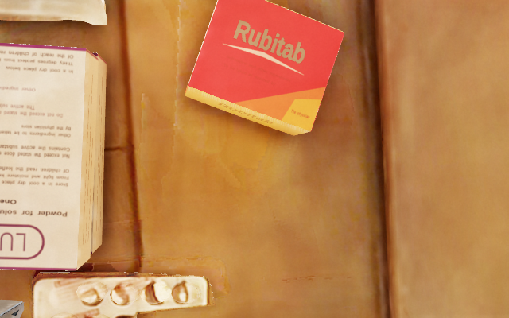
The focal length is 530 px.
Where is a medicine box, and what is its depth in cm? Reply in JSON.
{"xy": [101, 133], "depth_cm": 27.4}
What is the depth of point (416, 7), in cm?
24.6
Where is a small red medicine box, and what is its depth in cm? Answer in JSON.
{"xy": [249, 71], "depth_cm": 26.1}
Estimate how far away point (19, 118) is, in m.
0.229
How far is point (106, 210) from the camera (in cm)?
28.7
